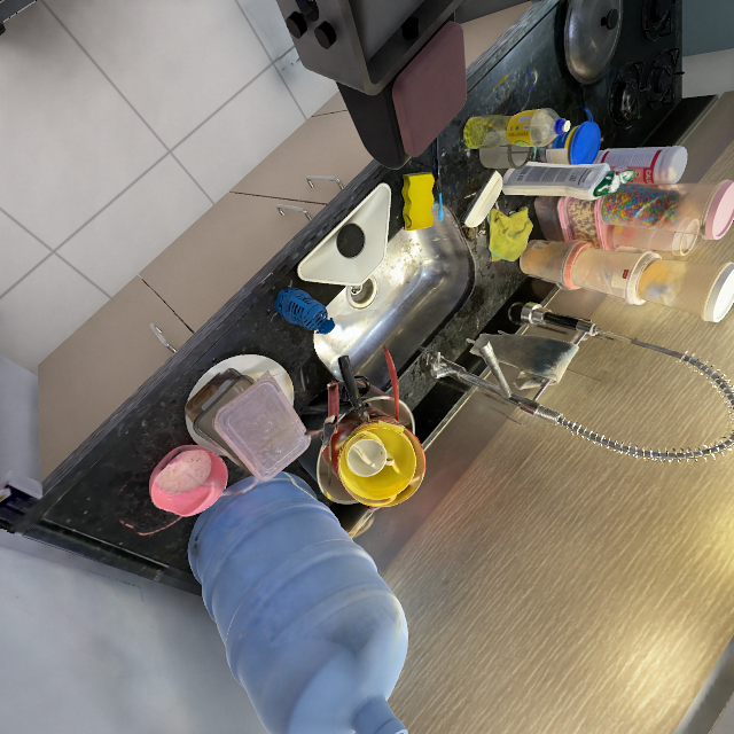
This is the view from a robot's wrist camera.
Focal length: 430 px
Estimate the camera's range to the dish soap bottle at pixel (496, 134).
859mm from the camera.
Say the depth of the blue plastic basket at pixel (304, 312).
Somewhere near 731mm.
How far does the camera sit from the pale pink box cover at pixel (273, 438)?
787mm or so.
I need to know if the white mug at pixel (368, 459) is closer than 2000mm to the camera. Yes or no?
yes
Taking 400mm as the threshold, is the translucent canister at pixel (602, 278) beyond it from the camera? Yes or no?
yes
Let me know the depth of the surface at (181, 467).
The surface at (181, 467) sits about 793mm away.
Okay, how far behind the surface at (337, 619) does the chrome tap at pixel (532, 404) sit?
It's 288mm deeper.
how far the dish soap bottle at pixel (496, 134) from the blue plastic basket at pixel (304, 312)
It's about 538mm.
